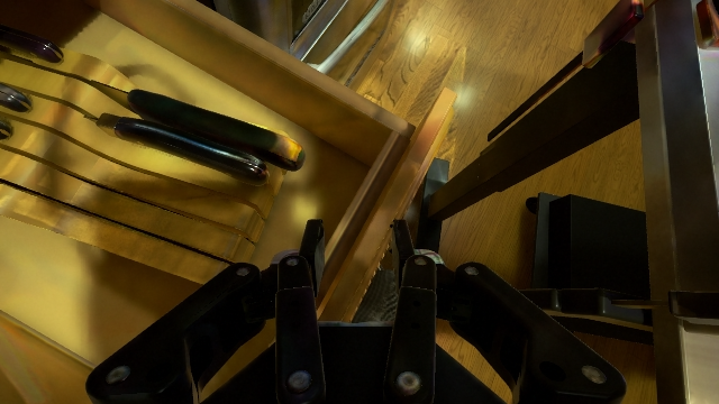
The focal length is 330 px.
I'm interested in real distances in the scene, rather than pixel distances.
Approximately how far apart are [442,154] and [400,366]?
120.6 cm

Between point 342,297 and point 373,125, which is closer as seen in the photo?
point 342,297

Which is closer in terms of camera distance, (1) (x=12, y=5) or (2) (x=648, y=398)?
(1) (x=12, y=5)

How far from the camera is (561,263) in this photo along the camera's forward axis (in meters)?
1.012

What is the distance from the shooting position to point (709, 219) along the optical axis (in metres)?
0.234

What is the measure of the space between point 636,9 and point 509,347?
383mm

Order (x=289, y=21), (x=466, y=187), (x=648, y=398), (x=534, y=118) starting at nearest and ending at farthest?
1. (x=289, y=21)
2. (x=534, y=118)
3. (x=466, y=187)
4. (x=648, y=398)

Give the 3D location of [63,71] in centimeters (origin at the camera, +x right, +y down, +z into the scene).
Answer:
(-22.9, -10.1, 25.7)

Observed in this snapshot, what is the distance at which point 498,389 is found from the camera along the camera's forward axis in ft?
3.401

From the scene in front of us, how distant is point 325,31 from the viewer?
0.599 m

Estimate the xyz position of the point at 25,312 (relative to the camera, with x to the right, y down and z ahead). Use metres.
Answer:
(-0.258, 0.085, 0.256)

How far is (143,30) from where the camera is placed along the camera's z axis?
0.325 meters

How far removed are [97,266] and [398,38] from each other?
135.0cm

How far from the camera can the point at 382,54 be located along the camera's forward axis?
4.296ft

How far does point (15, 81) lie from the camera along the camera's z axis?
256 millimetres

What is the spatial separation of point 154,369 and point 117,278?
0.236 meters

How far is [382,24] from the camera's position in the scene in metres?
1.029
